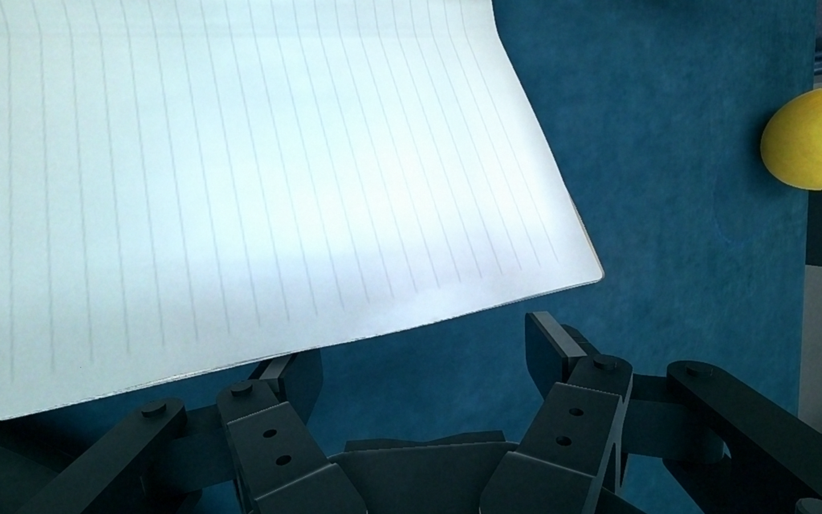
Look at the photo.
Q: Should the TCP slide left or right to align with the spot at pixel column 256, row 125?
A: Confirmed: left.
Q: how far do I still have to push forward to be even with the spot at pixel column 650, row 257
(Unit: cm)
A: The spot at pixel column 650, row 257: 12.7 centimetres.
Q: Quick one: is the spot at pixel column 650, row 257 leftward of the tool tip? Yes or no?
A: no
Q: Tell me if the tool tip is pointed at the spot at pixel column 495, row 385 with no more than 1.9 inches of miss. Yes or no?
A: no
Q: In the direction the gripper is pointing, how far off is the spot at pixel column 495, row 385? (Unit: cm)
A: The spot at pixel column 495, row 385: 8.0 centimetres.
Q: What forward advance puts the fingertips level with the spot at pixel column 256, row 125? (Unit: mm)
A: 8 millimetres or so.
